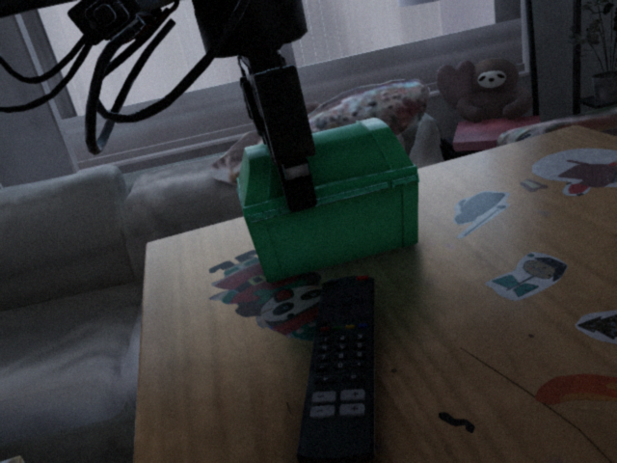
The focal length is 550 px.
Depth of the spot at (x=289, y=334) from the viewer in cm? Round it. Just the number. 37
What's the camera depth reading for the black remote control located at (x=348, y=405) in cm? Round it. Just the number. 28
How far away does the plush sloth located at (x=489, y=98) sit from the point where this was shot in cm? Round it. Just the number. 187
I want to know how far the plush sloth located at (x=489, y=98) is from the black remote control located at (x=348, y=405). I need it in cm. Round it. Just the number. 178
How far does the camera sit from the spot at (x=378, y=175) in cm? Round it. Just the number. 41
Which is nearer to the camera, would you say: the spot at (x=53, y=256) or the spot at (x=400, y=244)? spot at (x=400, y=244)
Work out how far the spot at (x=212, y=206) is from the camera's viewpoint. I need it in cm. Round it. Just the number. 162
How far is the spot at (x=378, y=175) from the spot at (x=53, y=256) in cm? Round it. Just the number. 149
